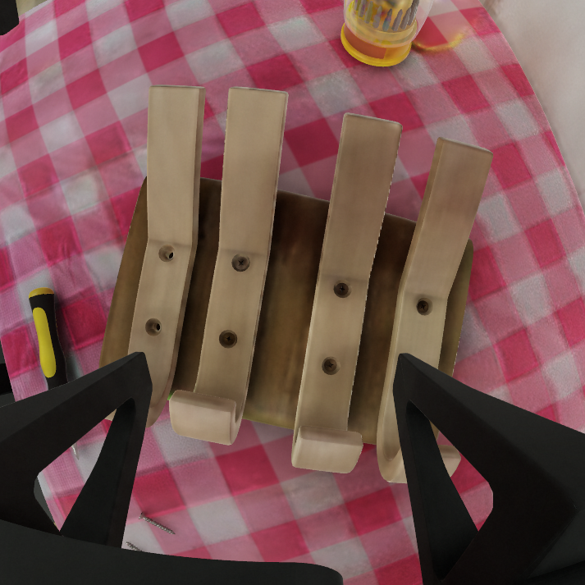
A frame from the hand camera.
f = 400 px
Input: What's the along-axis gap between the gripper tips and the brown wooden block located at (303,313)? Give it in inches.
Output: 3.2
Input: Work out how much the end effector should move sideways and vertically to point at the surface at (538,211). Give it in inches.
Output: 7.1 to the right, 0.6 up
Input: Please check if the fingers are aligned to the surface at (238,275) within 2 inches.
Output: Yes.
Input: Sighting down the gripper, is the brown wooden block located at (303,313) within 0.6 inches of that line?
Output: No.
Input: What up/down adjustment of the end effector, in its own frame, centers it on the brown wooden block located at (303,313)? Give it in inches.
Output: 1.1 down
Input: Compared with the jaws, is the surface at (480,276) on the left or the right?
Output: right
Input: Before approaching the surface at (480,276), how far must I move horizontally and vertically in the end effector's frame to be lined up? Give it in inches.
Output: 5.1 to the right, 1.1 down
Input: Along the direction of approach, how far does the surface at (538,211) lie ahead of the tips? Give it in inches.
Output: 5.9
